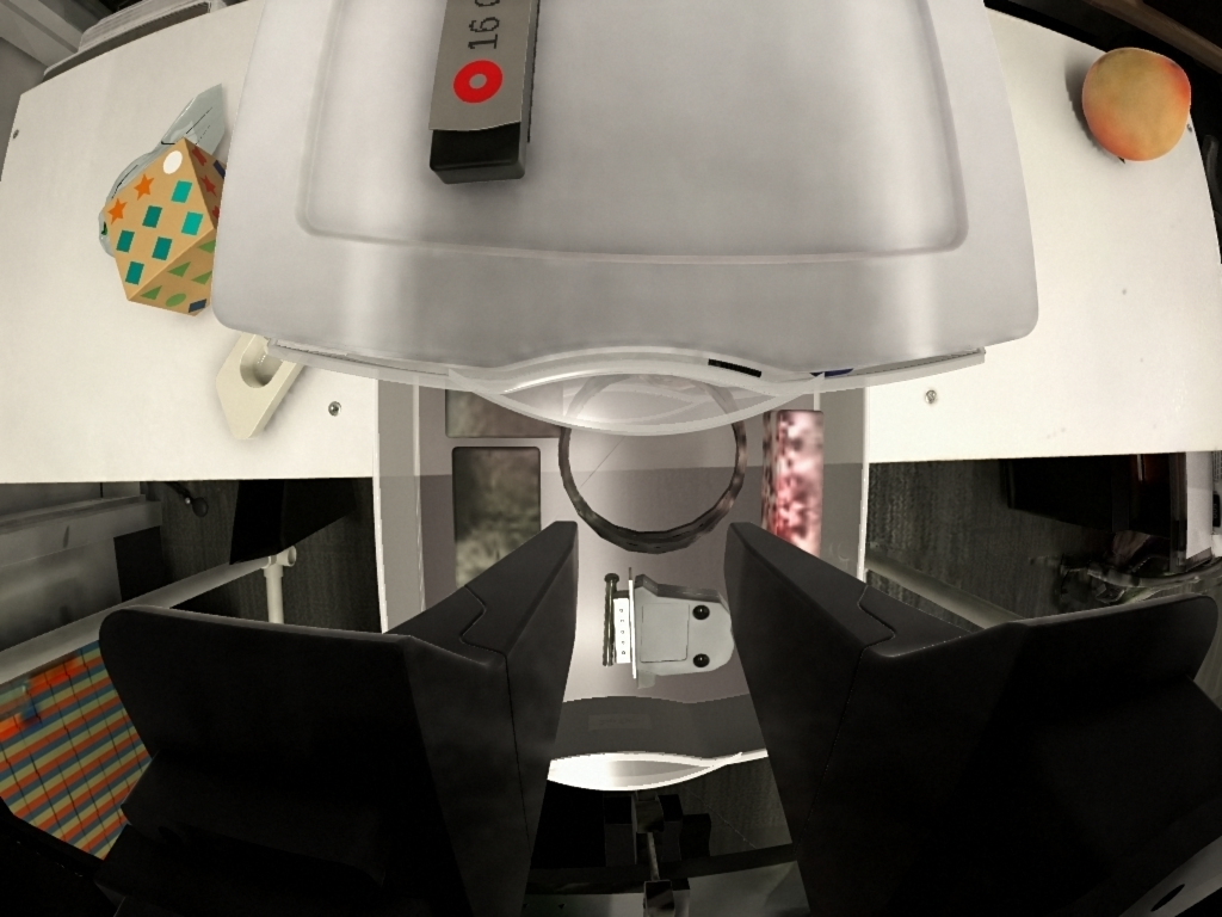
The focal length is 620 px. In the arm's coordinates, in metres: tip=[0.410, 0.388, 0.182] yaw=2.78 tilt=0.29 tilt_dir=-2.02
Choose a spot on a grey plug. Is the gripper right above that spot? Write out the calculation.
Grey plug: pixel (672, 634)
Going straight down, the gripper lands at: (622, 484)
Gap right in the picture ≈ 0.017 m
Gap up in the picture ≈ -0.051 m
Picture right, in the arm's axes = (cos(yaw), sin(yaw)) = (cos(2.78), sin(2.78)) = (-0.935, 0.354)
Picture up, in the arm's axes = (-sin(yaw), cos(yaw)) = (-0.354, -0.935)
Move = gap right × picture right + gap up × picture up = 0.017 × (-0.935, 0.354) + (-0.051) × (-0.354, -0.935) = (0.002, 0.054) m
Goal = tip + move = (0.410, 0.388) + (0.002, 0.054) = (0.412, 0.442) m
Length of the move = √(0.002² + 0.054²) = 0.054 m
Lined up (within 0.02 m)? 0.054 ≥ 0.02, so no
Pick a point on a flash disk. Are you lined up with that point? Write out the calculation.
Flash disk: pixel (483, 30)
Going straight down, the gripper lands at: (622, 484)
Gap right in the picture ≈ -0.032 m
Gap up in the picture ≈ 0.097 m
Picture right, in the arm's axes = (cos(yaw), sin(yaw)) = (cos(2.78), sin(2.78)) = (-0.935, 0.354)
Picture up, in the arm's axes = (-sin(yaw), cos(yaw)) = (-0.354, -0.935)
Move = gap right × picture right + gap up × picture up = -0.032 × (-0.935, 0.354) + 0.097 × (-0.354, -0.935) = (-0.004, -0.102) m
Goal = tip + move = (0.410, 0.388) + (-0.004, -0.102) = (0.406, 0.286) m
Length of the move = √((-0.004)² + (-0.102)²) = 0.102 m
Lined up (within 0.02 m)? 0.102 ≥ 0.02, so no
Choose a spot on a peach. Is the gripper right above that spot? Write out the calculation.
Peach: pixel (1128, 114)
Going straight down, the gripper lands at: (622, 484)
Gap right in the picture ≈ 0.302 m
Gap up in the picture ≈ 0.215 m
Picture right, in the arm's axes = (cos(yaw), sin(yaw)) = (cos(2.78), sin(2.78)) = (-0.935, 0.354)
Picture up, in the arm's axes = (-sin(yaw), cos(yaw)) = (-0.354, -0.935)
Move = gap right × picture right + gap up × picture up = 0.302 × (-0.935, 0.354) + 0.215 × (-0.354, -0.935) = (-0.358, -0.094) m
Goal = tip + move = (0.410, 0.388) + (-0.358, -0.094) = (0.052, 0.294) m
Length of the move = √((-0.358)² + (-0.094)²) = 0.370 m
Lined up (within 0.02 m)? 0.370 ≥ 0.02, so no
